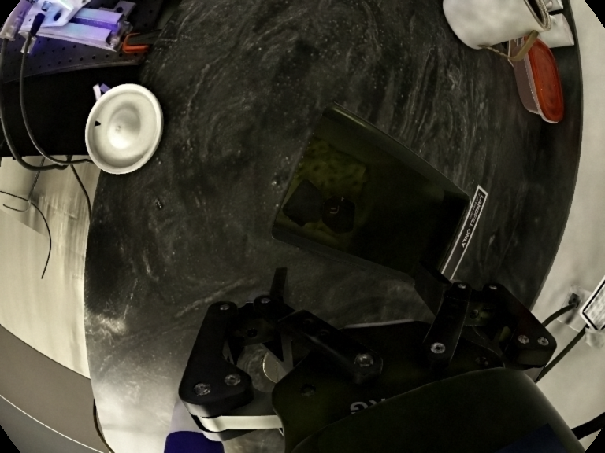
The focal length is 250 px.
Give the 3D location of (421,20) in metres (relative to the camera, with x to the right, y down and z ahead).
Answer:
(0.150, -0.259, 0.212)

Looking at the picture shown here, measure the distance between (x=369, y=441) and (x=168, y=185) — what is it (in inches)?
8.98

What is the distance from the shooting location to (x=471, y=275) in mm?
340

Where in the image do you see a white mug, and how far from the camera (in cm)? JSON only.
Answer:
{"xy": [488, 14], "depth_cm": 15.7}

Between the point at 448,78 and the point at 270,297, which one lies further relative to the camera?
the point at 448,78

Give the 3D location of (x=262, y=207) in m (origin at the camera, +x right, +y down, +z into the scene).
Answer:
(-0.037, -0.018, 0.229)

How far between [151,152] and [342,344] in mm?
205

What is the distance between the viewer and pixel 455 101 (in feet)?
0.82

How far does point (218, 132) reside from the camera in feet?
0.66

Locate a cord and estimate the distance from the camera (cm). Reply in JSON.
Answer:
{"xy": [540, 377], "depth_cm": 15.9}

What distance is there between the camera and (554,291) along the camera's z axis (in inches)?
10.14

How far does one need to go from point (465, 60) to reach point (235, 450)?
2.470 feet

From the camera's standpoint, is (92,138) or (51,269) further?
(51,269)

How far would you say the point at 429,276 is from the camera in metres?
0.13

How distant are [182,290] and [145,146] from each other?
0.475 ft

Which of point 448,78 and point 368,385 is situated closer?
point 368,385

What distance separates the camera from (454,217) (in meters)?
0.32

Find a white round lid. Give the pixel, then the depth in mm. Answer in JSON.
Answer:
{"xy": [125, 143], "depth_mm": 175}

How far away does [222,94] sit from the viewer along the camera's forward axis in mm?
192

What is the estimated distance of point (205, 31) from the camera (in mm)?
170
